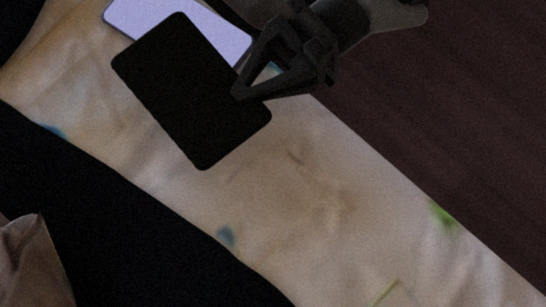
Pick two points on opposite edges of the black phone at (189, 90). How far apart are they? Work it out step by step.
Physical size ≈ 8.9 cm
Endpoints: (155, 120), (226, 60)
Size in the image = √((226 − 155)² + (120 − 60)²) = 93 px
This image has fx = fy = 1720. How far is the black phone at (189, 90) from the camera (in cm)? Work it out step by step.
Depth = focal length × physical size ÷ size in the image = 1720 × 8.9 ÷ 93 = 164.6 cm
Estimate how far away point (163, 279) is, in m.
1.633
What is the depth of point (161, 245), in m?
1.647
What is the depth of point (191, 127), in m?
1.626
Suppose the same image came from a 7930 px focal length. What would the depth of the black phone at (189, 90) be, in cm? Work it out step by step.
Depth = focal length × physical size ÷ size in the image = 7930 × 8.9 ÷ 93 = 758.9 cm
